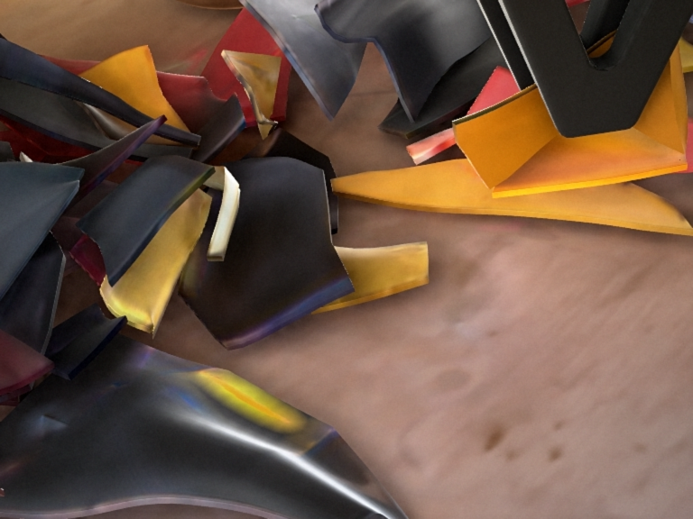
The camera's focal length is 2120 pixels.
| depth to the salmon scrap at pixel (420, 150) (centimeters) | 50.1 |
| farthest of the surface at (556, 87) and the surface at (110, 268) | surface at (110, 268) |
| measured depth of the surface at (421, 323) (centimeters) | 44.7 |
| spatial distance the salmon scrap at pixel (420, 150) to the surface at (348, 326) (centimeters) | 6.7 |
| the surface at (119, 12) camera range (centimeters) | 60.7 |
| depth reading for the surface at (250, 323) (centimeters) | 44.9 |
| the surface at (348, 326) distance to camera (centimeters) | 45.0 |
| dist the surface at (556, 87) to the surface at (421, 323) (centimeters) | 8.2 |
